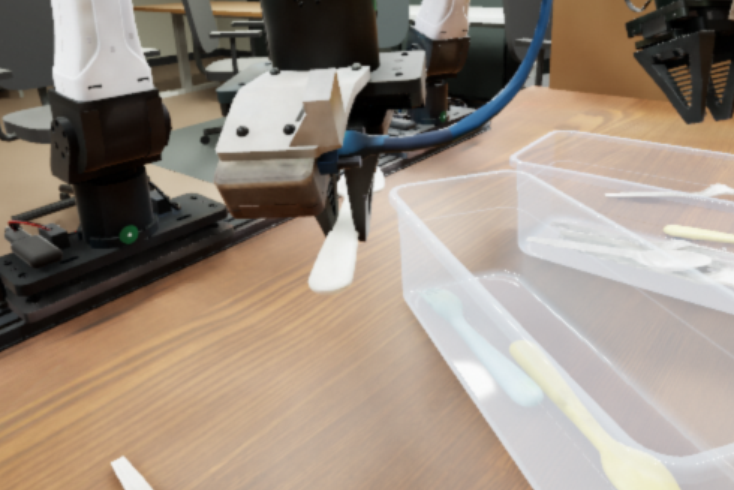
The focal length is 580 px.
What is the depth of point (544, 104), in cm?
118.1
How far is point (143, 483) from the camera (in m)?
0.329
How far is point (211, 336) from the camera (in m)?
0.467
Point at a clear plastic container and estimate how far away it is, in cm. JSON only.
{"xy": [601, 384], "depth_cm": 40.0}
